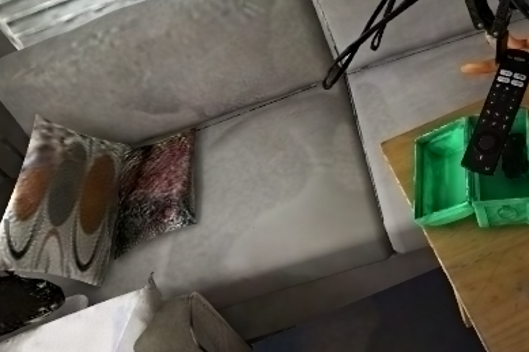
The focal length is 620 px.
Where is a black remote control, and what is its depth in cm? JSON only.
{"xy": [503, 105], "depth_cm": 68.5}
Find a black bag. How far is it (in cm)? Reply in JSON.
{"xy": [14, 311], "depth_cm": 142.6}
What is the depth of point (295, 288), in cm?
159.4
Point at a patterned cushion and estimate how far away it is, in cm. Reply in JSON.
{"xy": [56, 200], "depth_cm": 157.5}
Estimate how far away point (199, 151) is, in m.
1.778
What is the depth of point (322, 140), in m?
1.674
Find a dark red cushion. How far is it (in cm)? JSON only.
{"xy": [166, 195], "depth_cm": 163.2}
